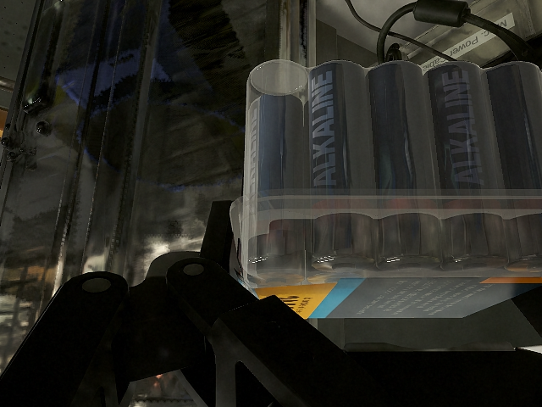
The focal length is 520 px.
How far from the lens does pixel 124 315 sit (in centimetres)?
10.2

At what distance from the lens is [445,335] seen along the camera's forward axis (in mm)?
443

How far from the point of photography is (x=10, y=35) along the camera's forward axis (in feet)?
3.217

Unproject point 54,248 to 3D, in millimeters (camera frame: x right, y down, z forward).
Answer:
(-205, 43, 496)

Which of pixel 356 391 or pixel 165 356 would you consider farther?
pixel 165 356

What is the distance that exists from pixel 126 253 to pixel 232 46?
19.5cm

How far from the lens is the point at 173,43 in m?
0.496

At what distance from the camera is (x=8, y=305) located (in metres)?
0.516

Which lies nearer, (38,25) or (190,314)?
(190,314)

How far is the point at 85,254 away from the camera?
0.450m

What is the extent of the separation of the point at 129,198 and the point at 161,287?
0.354 meters

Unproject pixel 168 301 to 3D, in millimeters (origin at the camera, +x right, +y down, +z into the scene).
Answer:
(-21, 20, 106)

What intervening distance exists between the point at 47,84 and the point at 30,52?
72 millimetres

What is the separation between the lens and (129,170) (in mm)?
457

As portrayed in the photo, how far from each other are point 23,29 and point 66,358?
42.35 inches

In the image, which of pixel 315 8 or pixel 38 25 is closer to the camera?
pixel 315 8

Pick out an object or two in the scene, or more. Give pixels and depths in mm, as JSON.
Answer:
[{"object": "black power cable", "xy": [438, 10], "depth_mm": 357}]

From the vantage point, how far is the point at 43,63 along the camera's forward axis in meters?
0.625
